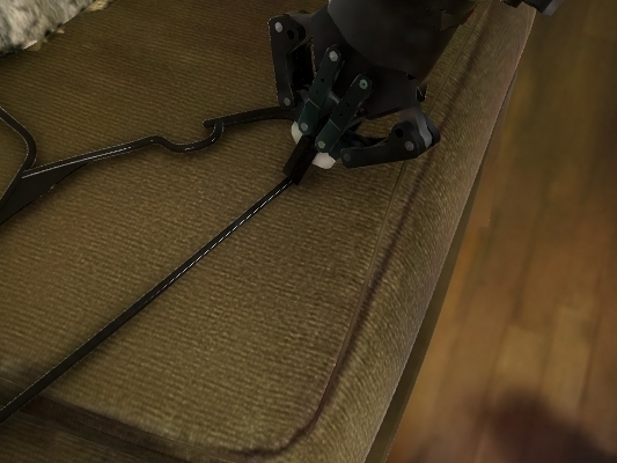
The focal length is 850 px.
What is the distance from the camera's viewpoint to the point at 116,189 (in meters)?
0.580

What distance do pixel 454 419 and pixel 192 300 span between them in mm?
553

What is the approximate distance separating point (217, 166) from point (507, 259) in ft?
2.115

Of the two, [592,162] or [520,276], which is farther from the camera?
[592,162]

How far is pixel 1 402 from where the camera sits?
521mm

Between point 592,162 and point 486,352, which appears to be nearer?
point 486,352

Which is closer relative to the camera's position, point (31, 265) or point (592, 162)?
point (31, 265)

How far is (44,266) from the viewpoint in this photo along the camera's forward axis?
54.8 centimetres

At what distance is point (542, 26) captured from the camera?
1431 millimetres

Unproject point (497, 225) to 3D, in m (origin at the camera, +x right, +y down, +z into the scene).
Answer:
(0.259, -0.009, 1.171)

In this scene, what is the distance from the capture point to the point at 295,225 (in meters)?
0.560

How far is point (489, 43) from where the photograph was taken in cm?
67.8

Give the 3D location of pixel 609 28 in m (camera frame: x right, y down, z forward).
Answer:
(0.506, -0.342, 1.432)

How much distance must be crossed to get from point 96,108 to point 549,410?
2.149 ft

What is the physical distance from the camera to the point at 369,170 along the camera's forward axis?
58.4 centimetres

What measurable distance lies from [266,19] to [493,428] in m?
0.565

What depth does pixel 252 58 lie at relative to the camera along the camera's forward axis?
645 mm

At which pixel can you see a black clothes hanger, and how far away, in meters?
(36, 177), 0.580 meters
